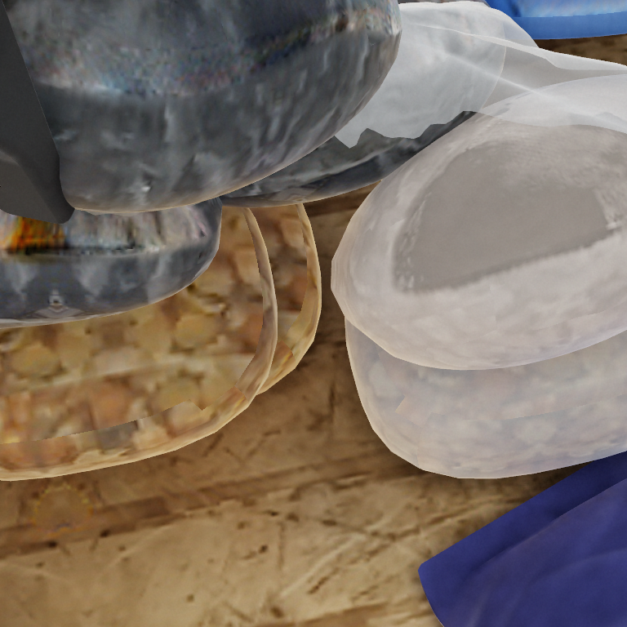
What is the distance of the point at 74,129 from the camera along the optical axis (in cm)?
32.1

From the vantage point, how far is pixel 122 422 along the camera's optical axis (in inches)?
16.69

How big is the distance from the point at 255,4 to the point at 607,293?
0.314 ft

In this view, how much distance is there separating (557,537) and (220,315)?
3.80 inches

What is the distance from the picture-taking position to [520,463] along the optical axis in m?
0.456

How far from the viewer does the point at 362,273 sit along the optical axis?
1.288 ft

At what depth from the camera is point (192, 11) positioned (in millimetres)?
325

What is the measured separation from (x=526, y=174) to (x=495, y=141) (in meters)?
0.014

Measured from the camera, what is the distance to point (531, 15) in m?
0.414

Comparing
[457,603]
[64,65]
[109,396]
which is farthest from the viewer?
[457,603]

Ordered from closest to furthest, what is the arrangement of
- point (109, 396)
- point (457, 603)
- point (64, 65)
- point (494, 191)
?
point (64, 65) → point (494, 191) → point (109, 396) → point (457, 603)

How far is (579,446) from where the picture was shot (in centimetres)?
45.4

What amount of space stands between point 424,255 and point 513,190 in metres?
0.021

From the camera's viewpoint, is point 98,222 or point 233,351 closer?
point 98,222

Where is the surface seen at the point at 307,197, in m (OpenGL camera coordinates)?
(-0.001, 0.024, -0.410)

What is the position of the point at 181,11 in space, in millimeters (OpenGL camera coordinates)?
(-22, 51, -325)

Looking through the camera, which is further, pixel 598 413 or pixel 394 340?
pixel 598 413

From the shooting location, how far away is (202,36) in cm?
32.5

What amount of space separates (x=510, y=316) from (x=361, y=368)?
0.087 m

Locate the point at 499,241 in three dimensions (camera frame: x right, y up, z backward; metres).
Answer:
(0.036, 0.014, -0.373)

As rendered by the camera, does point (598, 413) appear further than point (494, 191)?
Yes

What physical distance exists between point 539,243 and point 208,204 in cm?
6.8

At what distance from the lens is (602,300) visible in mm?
379
